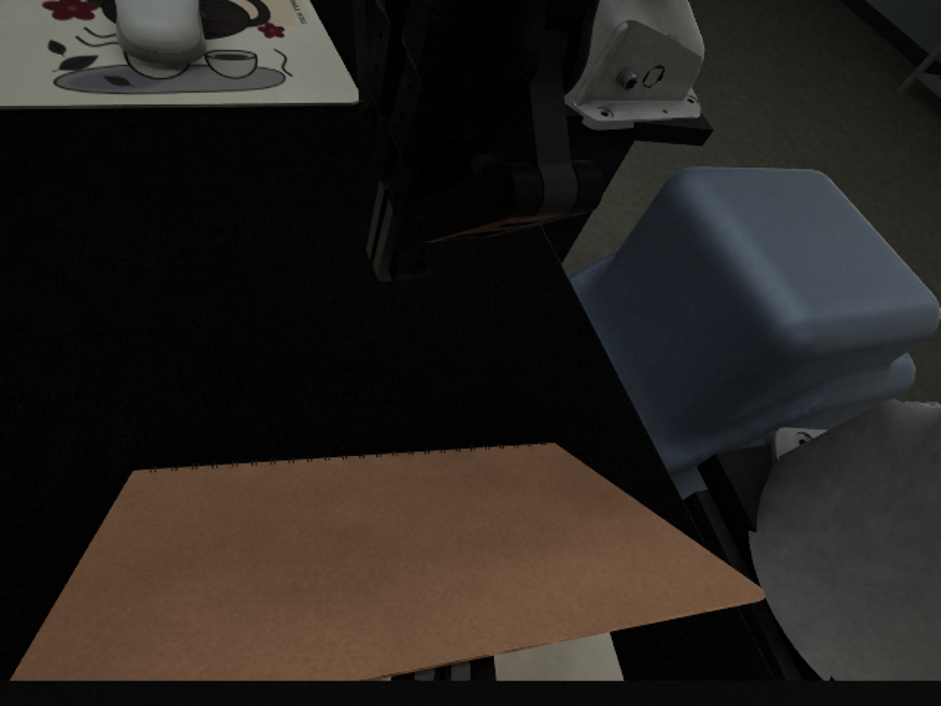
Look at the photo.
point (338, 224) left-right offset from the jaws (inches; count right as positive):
-3.2
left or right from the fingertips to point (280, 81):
left
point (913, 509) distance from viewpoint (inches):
10.0
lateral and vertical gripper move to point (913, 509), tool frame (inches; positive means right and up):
(7.9, 0.9)
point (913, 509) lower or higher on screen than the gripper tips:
higher
